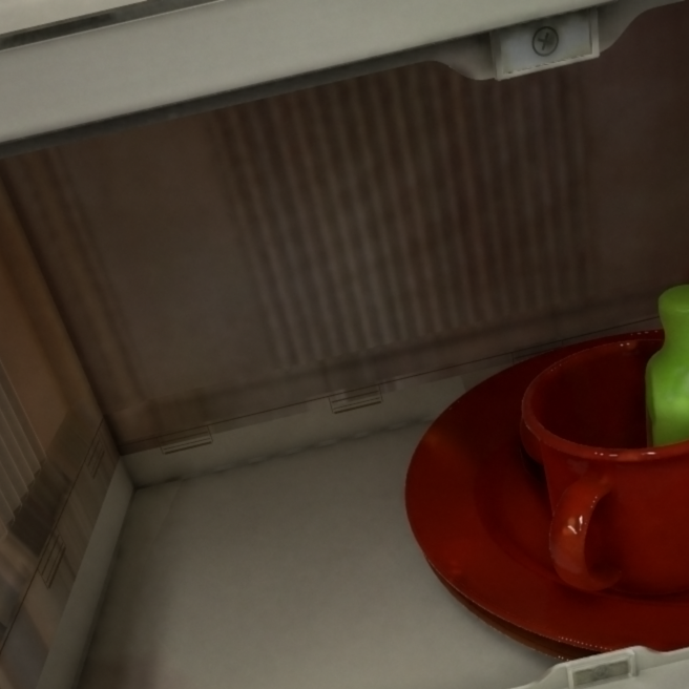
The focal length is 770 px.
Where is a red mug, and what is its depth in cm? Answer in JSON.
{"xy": [637, 525], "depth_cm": 30.3}
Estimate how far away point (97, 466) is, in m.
0.47
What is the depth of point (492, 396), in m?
0.47
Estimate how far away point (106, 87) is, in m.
0.15
